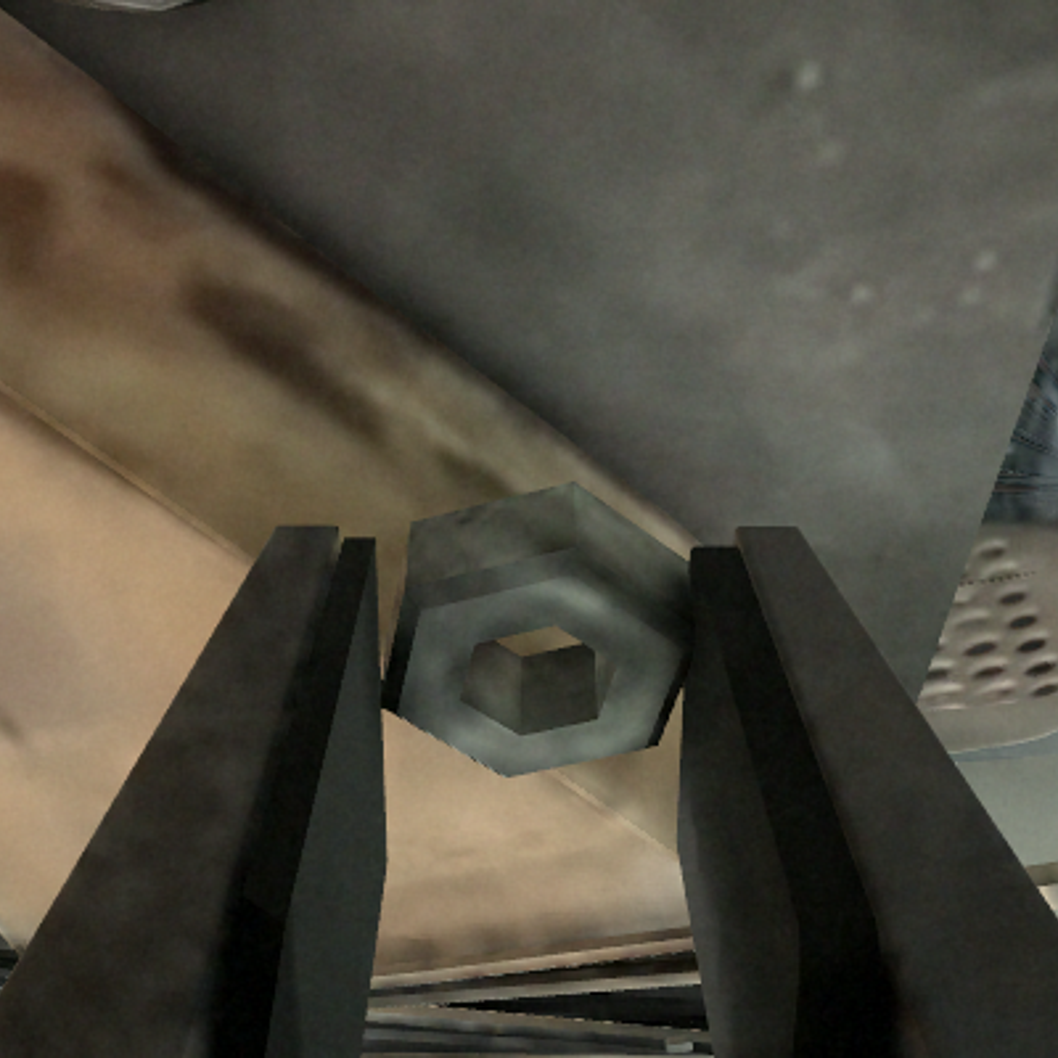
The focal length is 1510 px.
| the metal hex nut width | 0.02 m |
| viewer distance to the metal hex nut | 0.09 m |
